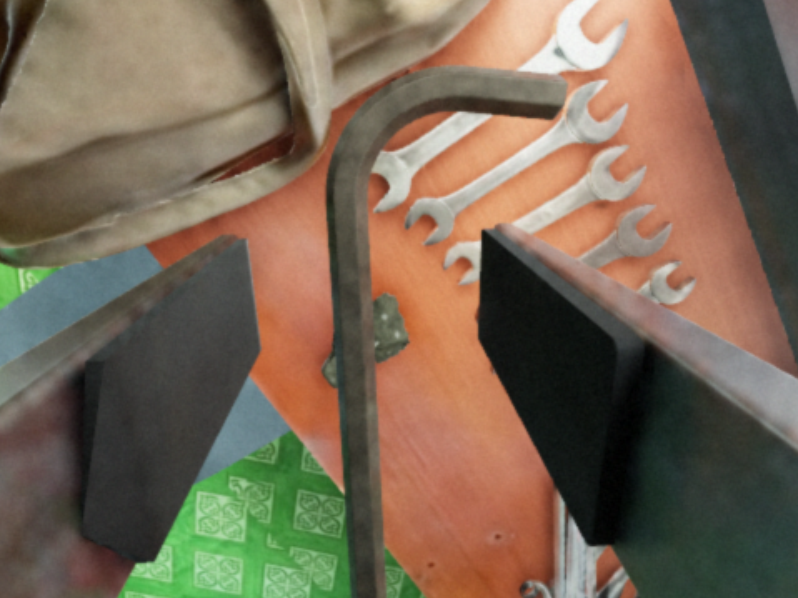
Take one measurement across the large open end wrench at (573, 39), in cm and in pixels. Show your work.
Actual span ≈ 3.8 cm
Edge pixels: (553, 24), (606, 63)
Apparent span = √((606 − 553)² + (63 − 24)²) = 66 px
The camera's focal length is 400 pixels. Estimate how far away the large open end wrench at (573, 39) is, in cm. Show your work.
Depth = focal length × actual span / apparent span = 400 × 3.8 / 66 = 23.0 cm
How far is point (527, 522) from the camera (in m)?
0.330
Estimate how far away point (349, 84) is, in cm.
20.9
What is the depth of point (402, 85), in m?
0.094
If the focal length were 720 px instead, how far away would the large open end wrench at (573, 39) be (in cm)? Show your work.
Depth = focal length × actual span / apparent span = 720 × 3.8 / 66 = 41.5 cm
